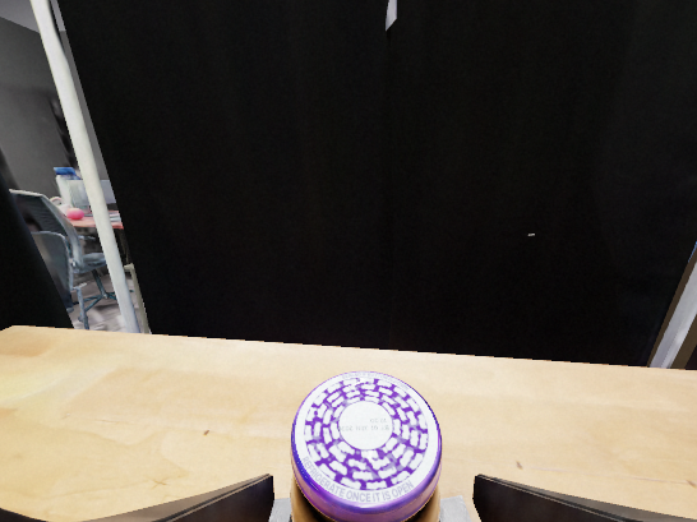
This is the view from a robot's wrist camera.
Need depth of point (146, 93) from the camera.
50.1 cm.
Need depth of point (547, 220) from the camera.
53.8 cm.
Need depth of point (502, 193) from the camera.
53.3 cm.
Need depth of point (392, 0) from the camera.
39.8 cm.
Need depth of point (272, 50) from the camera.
49.3 cm.
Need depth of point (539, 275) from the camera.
57.6 cm.
